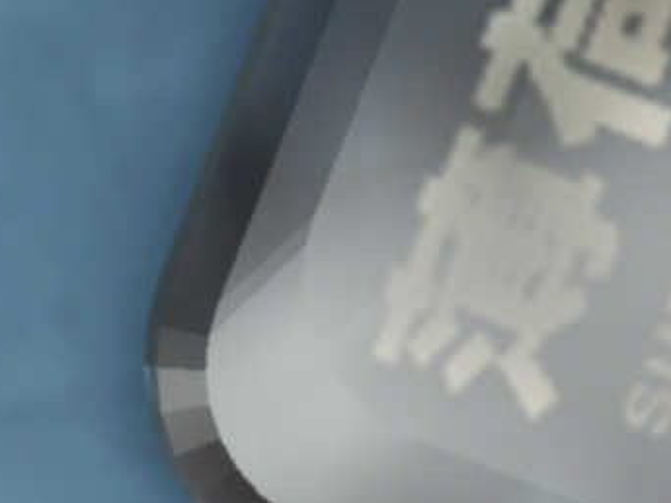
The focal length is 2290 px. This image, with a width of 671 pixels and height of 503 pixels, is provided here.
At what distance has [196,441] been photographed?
13.3 centimetres

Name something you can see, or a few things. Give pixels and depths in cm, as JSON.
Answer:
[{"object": "black tin", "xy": [592, 170], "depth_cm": 13.0}]

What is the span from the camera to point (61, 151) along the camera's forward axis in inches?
6.21

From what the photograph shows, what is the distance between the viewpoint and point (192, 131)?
15.7cm

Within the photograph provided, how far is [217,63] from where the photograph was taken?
0.514 feet

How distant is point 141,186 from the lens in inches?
6.20

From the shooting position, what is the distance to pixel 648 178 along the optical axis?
0.13 m

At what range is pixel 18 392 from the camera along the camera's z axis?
15.9cm
